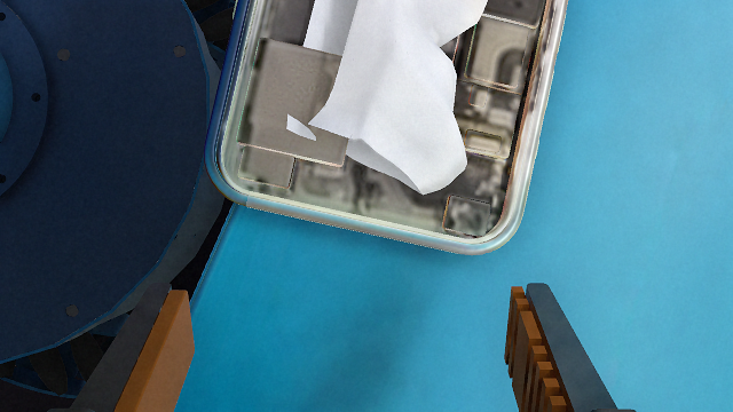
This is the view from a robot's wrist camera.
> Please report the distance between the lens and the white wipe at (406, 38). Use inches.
5.9
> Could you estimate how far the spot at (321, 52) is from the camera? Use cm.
16.3
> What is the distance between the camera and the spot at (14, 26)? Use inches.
28.0
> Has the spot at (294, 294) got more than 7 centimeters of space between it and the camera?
yes
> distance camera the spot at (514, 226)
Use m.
0.163
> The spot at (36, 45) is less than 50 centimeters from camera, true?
no
